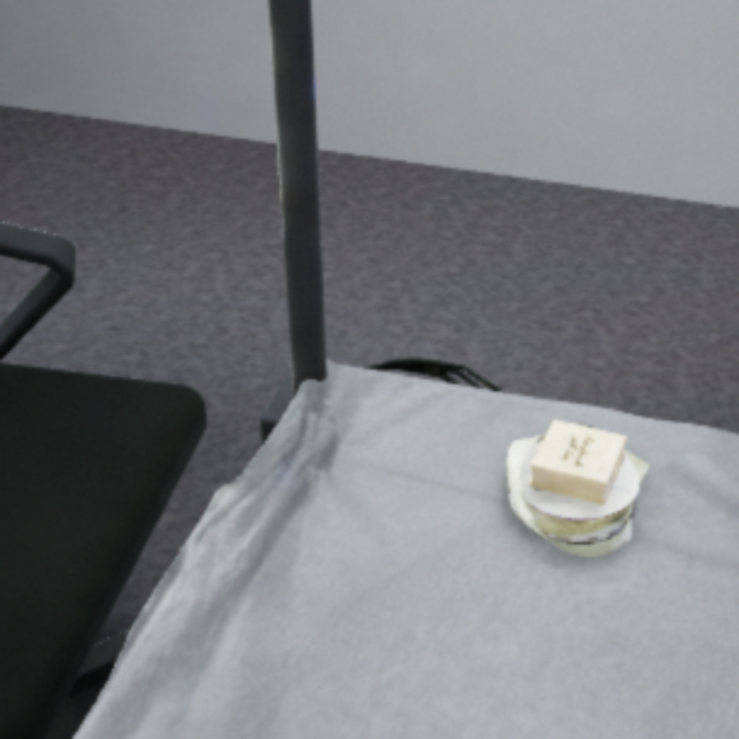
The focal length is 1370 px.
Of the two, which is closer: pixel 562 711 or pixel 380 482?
pixel 562 711

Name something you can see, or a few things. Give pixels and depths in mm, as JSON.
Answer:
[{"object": "tan wooden block", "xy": [582, 472], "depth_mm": 846}]

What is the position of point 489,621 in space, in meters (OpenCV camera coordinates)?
(0.071, 0.149, 0.803)

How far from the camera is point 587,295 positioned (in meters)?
2.472

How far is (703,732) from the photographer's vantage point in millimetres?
730

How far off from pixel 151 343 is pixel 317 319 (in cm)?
142.5

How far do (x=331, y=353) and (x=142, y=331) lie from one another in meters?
0.335

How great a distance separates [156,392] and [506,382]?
91.7 cm

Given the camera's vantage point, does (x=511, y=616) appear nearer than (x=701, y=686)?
No

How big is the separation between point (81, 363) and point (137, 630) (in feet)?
5.089

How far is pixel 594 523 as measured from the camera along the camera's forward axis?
0.854 m

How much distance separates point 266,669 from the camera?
77.5 centimetres

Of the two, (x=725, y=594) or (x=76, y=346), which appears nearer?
(x=725, y=594)

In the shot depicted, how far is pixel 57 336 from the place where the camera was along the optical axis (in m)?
2.372

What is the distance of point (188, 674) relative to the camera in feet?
2.533

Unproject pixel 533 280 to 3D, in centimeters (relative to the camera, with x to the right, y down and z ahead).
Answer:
(30.3, -16.4, 251.5)

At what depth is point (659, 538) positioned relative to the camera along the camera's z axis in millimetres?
861

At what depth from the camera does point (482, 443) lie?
94.3 cm
